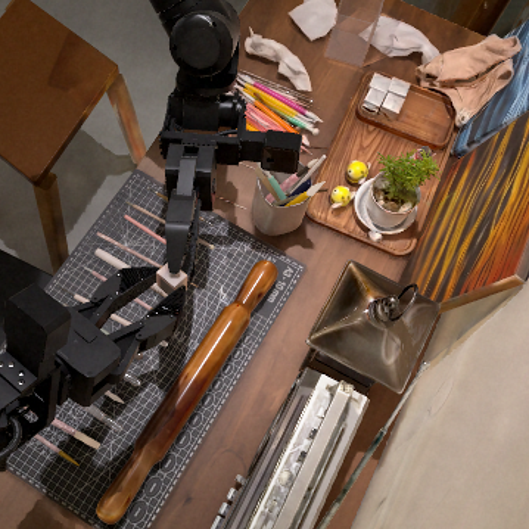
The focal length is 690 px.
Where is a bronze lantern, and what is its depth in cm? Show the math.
Position in the image: (373, 333)
Edge pixels: (321, 310), (419, 355)
Span in pixels = √((419 - 321)² + (355 - 310)²) = 108 px
Physical span ≈ 12.2 cm
Depth = focal length × physical span / span in pixels = 690 × 12.2 / 108 = 77.9 cm
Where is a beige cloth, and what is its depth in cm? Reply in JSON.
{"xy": [469, 97], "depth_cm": 109.1}
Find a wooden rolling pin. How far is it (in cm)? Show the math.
Position in the image: (171, 413)
Edge pixels: (103, 521), (270, 261)
Span in pixels = √((270 - 103)² + (521 - 261)²) = 309 px
Physical span ≈ 40.0 cm
Depth = focal length × physical span / span in pixels = 690 × 40.0 / 309 = 89.3 cm
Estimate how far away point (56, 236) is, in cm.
154.8
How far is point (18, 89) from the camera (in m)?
1.451
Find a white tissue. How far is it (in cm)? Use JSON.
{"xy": [391, 41], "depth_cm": 115.0}
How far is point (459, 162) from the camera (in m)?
1.053
